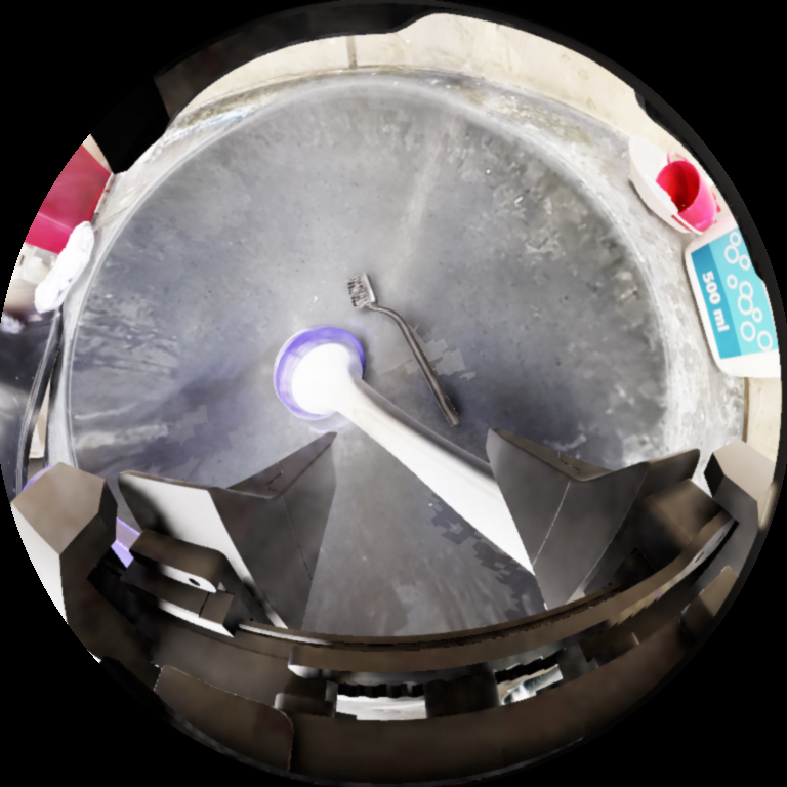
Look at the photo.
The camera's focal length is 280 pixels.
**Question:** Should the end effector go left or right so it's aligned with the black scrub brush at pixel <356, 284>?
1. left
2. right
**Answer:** 1. left

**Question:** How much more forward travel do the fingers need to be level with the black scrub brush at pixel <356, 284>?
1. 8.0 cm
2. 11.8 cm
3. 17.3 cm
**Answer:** 3. 17.3 cm

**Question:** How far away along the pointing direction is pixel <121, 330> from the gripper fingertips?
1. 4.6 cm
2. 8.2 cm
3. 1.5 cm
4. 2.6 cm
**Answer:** 2. 8.2 cm

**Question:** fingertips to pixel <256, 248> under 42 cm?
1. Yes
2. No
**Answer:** 1. Yes

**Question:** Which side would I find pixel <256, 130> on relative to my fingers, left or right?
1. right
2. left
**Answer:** 2. left

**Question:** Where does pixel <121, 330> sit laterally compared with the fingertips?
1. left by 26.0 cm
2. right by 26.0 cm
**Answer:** 1. left by 26.0 cm

